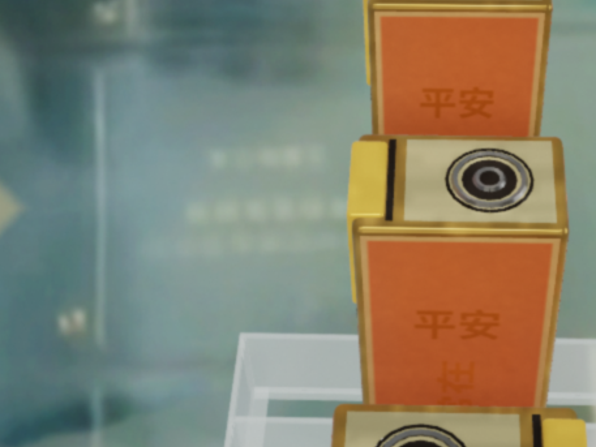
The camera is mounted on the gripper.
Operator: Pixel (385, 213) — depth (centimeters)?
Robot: 10.4 cm
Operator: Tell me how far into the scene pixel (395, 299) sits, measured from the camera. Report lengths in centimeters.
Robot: 10.9 cm
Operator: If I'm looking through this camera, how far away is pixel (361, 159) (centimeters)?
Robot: 10.8 cm
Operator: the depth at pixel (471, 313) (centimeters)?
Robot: 11.0 cm
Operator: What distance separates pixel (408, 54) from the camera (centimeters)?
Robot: 12.5 cm
